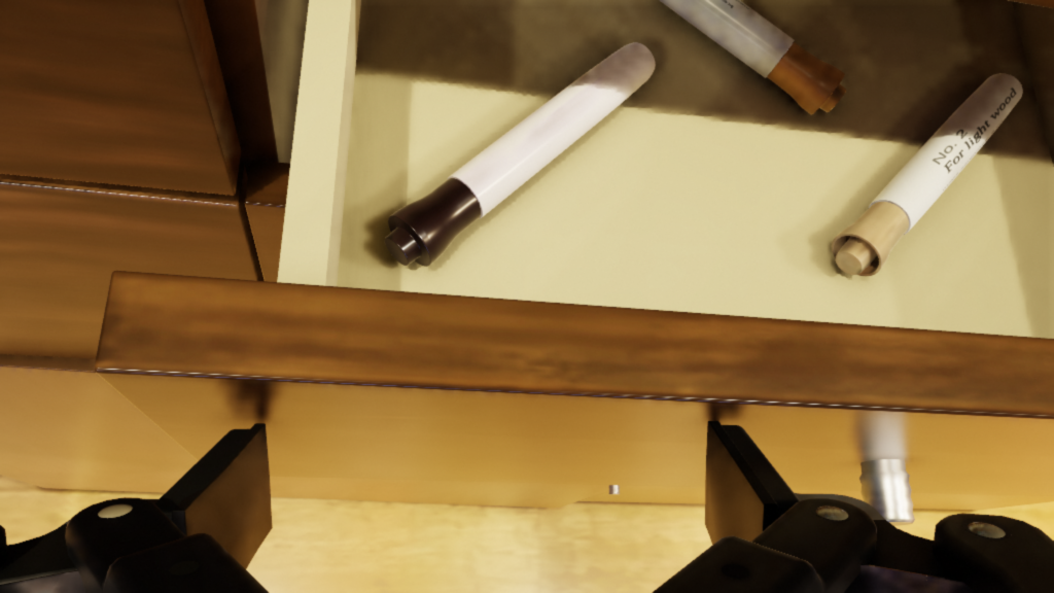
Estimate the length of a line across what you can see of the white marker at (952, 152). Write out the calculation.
Actual span ≈ 1.7 cm
Endpoints: (932, 135), (966, 164)
Apparent span = √((966 - 932)² + (164 - 135)²) = 45 px
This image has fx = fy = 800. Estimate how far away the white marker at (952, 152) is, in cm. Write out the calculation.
Depth = focal length · actual span / apparent span = 800 · 1.7 / 45 = 30.2 cm
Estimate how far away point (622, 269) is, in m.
0.269
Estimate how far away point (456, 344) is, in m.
0.132
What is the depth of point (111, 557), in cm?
9.8
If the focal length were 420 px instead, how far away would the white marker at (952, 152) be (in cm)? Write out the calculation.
Depth = focal length · actual span / apparent span = 420 · 1.7 / 45 = 15.9 cm
